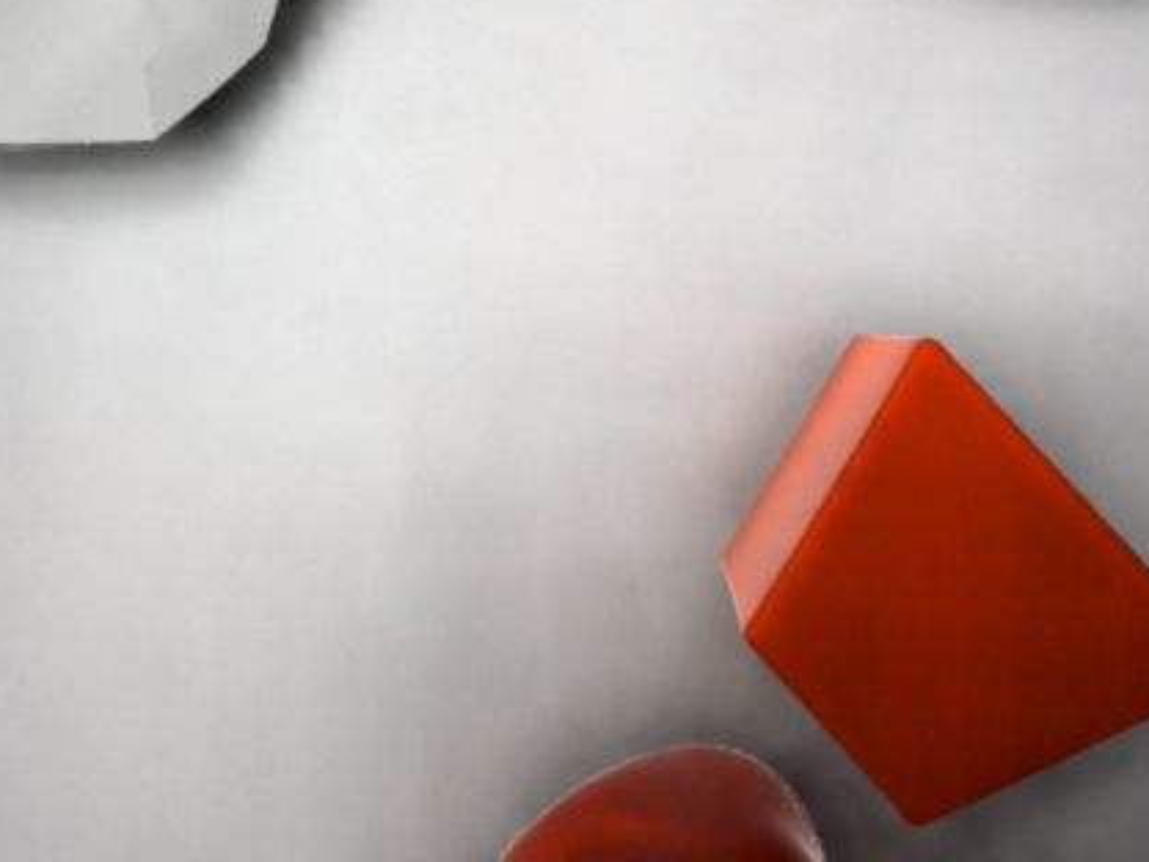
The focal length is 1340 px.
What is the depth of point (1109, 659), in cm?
11.9
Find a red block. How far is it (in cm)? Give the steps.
Pixel: (943, 601)
Edges: (814, 718), (1071, 482)
Apparent span = √((1071 − 814)² + (718 − 482)²) = 349 px
True span ≈ 3.1 cm
Depth = focal length × true span ÷ apparent span = 1340 × 3.1 ÷ 349 = 11.9 cm
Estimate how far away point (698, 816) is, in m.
0.135
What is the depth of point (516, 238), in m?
0.160
